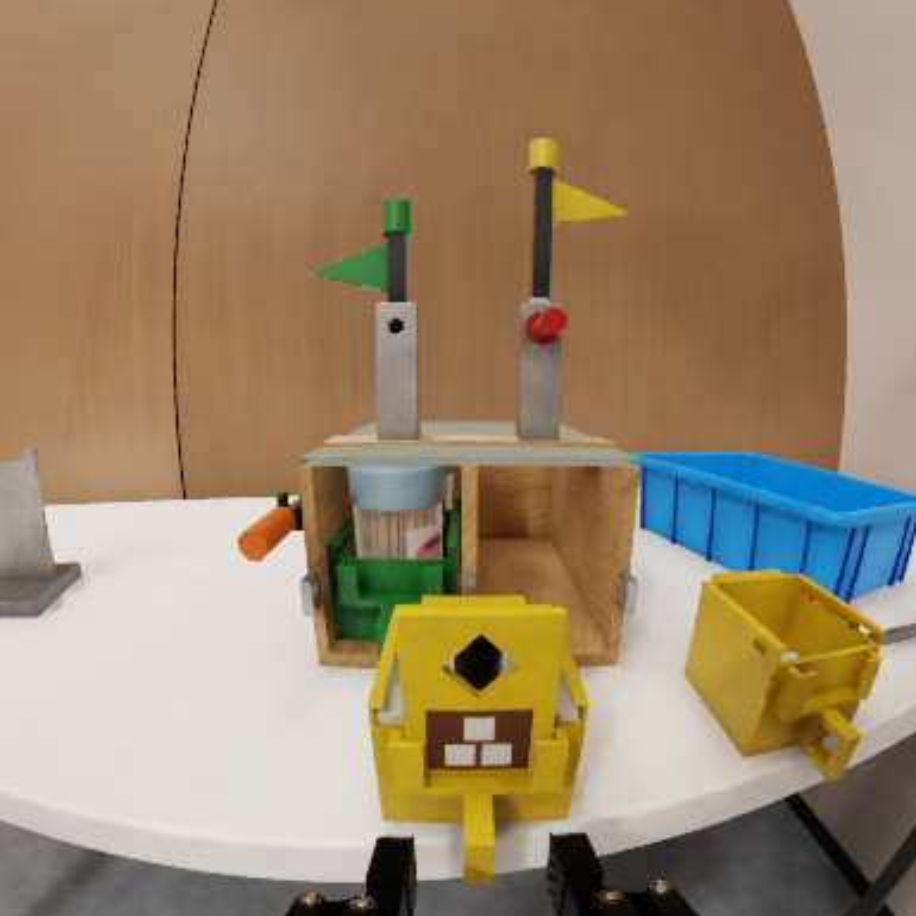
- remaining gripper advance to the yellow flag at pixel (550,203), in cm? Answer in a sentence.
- The approach depth from the fingertips to the yellow flag at pixel (550,203) is about 11.1 centimetres.
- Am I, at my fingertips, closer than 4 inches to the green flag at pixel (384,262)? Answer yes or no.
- no
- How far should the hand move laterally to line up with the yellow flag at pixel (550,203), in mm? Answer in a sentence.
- The left/right gap between the gripper fingers and the yellow flag at pixel (550,203) measures 41 millimetres to the right.
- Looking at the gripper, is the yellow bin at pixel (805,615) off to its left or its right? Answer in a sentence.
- To reach the yellow bin at pixel (805,615), the hand has to go right.
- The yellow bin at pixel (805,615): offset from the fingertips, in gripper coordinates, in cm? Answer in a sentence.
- Move 16.0 centimetres to the right, 3.6 centimetres up and 9.1 centimetres forward.
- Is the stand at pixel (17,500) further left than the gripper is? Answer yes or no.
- yes
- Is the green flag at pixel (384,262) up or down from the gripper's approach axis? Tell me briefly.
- It's up in the gripper's frame.
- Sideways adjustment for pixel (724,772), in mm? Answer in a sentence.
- Lining my fingers up with pixel (724,772) takes a sideways move of 94 millimetres to the right.
